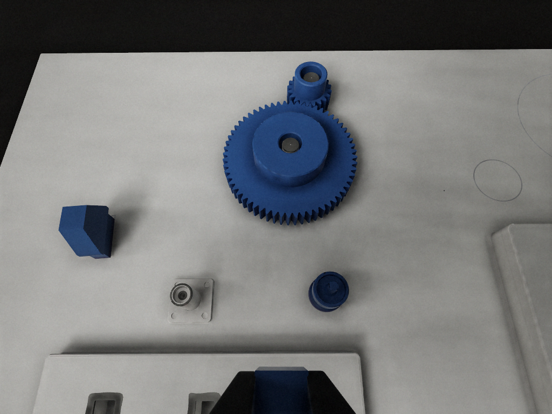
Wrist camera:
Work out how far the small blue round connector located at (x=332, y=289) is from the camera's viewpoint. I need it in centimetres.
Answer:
about 12.0 centimetres
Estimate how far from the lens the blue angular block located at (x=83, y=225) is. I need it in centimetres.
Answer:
about 12.6 centimetres
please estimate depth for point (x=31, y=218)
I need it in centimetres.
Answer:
about 15.5 centimetres
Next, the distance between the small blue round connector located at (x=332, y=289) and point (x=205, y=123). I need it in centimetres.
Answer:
about 10.8 centimetres
